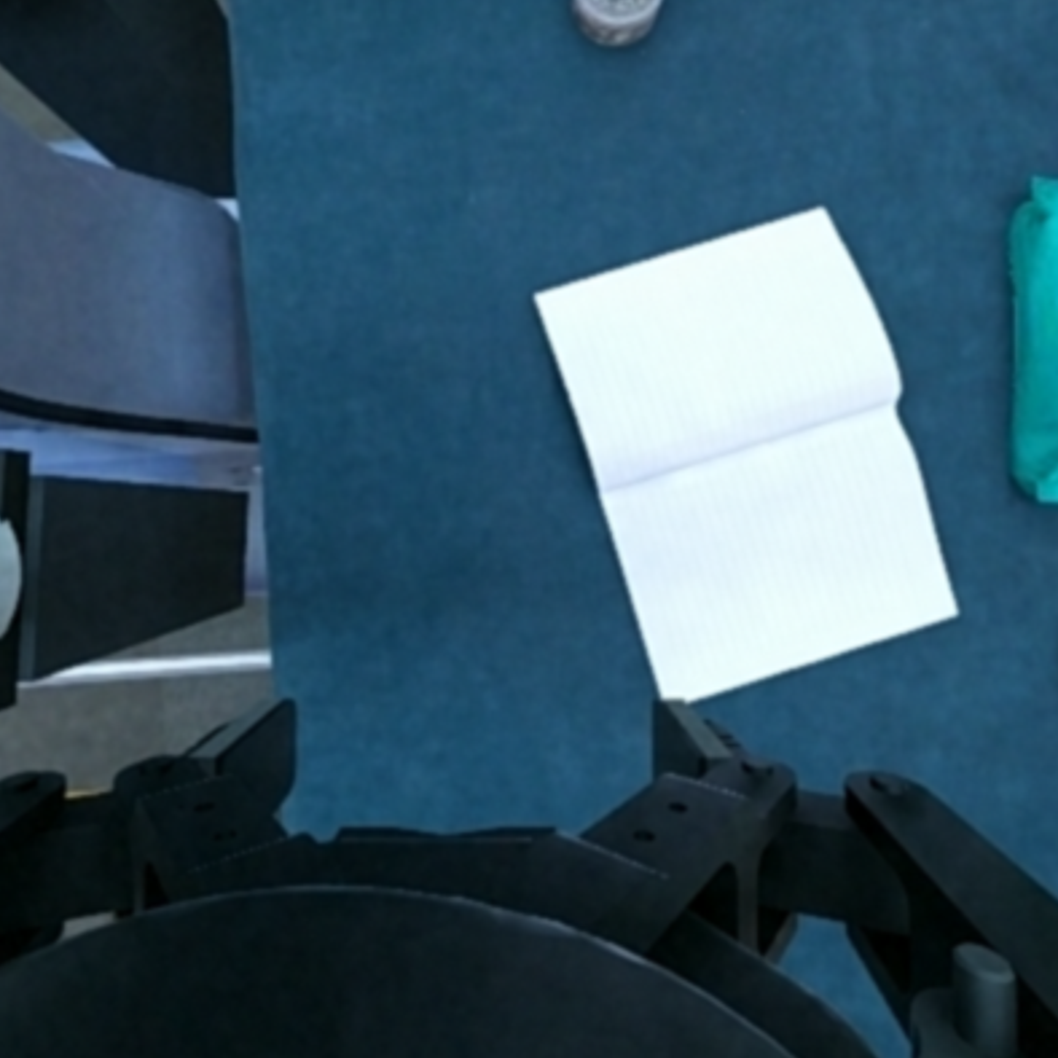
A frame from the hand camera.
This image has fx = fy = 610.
The open booklet sits 415 mm from the camera.
At full length, the open booklet measures close to 295 mm.
To fit around the open booklet, the fingers should spread 207 mm.
